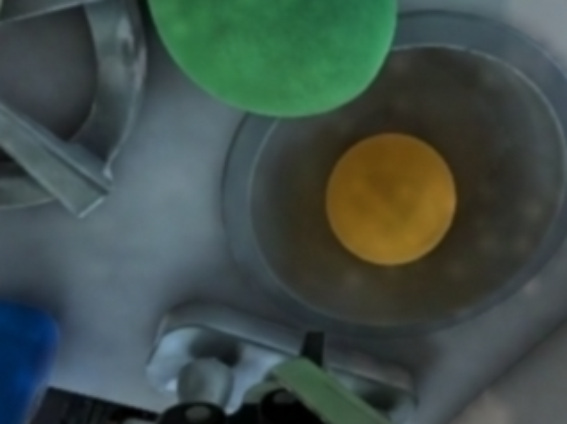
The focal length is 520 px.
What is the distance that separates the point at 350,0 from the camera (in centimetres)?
13.9

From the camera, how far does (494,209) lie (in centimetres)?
27.4

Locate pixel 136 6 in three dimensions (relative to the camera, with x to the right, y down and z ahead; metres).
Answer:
(-0.047, -0.065, 0.192)

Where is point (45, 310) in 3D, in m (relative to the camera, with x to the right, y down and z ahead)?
(-0.116, 0.052, 0.267)

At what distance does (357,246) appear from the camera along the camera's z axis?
0.25m

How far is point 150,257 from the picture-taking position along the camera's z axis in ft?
0.82

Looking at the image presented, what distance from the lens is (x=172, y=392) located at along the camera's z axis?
27.8cm

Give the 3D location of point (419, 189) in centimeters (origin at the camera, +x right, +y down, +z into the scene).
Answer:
(6.3, -0.8, 23.5)

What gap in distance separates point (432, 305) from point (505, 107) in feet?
0.35

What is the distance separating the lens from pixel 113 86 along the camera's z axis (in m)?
0.20

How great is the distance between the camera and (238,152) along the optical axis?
219mm

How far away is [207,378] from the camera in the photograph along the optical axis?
0.24 m

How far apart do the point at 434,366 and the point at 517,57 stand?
0.18 meters

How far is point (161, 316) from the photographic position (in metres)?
0.27

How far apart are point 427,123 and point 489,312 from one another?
0.11m

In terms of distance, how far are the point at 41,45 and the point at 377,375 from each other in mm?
214
